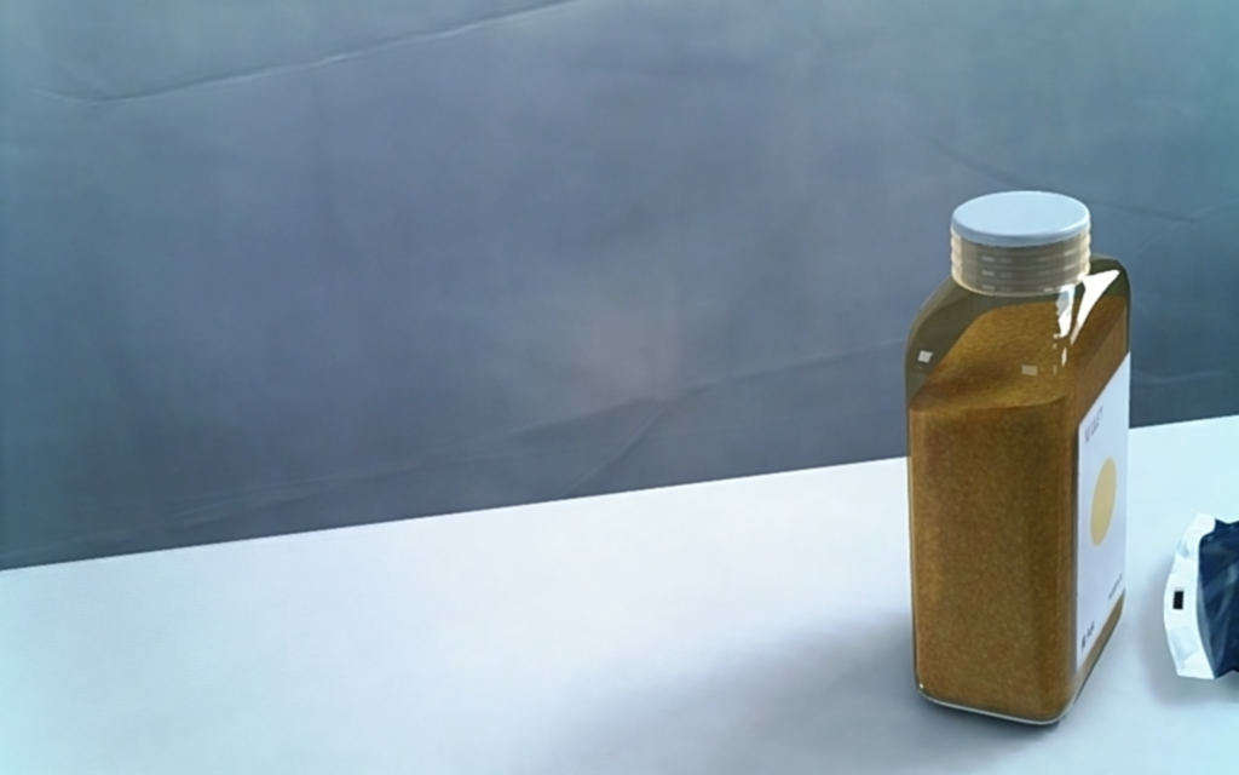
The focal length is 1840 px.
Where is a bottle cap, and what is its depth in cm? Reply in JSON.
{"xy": [1033, 265], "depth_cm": 53.8}
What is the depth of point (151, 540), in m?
1.090
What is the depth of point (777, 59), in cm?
101.9
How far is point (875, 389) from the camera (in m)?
1.111
